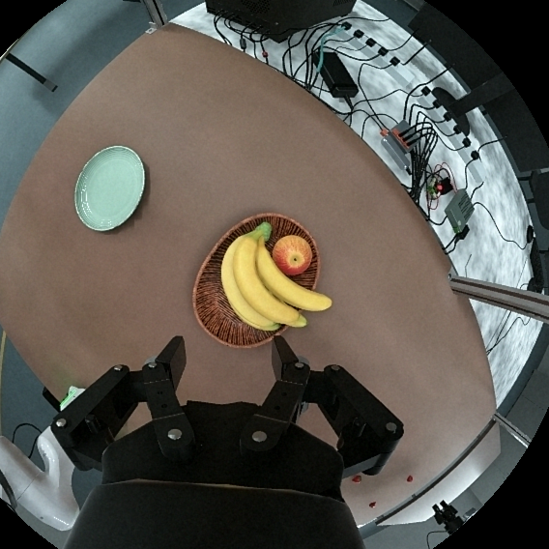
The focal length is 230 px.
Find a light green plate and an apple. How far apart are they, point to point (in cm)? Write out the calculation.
Light green plate: pixel (123, 187), depth ≈ 43.2 cm
Apple: pixel (296, 251), depth ≈ 38.1 cm
Difference across the image ≈ 39.5 cm
Depth difference = 43.2 - 38.1 = 5.1 cm
Distance = sqrt(difference across the image^2 + depth difference^2) = sqrt(39.5^2 + 5.1^2) = 39.8 cm
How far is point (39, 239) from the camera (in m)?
0.452
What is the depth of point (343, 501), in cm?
3.7
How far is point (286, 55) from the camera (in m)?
0.389
